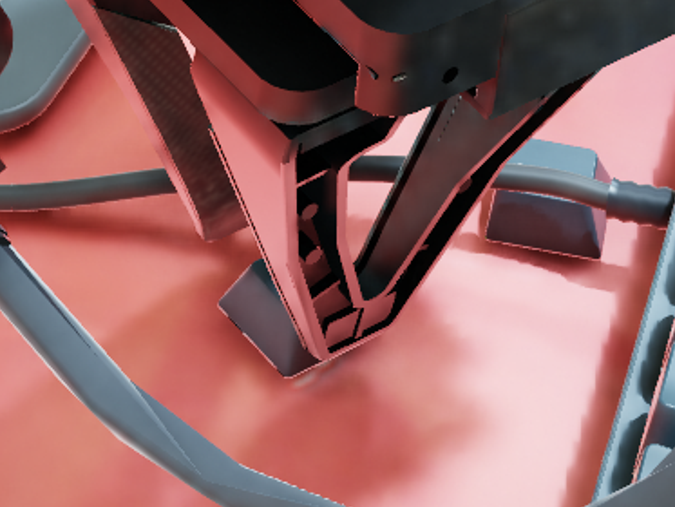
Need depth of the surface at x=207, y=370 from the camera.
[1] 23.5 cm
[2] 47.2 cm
2
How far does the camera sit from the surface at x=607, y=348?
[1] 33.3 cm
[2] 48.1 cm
2
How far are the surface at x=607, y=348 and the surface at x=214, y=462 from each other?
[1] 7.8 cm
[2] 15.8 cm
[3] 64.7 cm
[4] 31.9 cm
2
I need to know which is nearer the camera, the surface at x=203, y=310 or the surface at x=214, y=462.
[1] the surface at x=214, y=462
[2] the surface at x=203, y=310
1
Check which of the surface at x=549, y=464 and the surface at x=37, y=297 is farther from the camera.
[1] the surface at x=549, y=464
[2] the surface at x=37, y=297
1
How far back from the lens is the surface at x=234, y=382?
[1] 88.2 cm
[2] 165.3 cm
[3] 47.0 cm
3
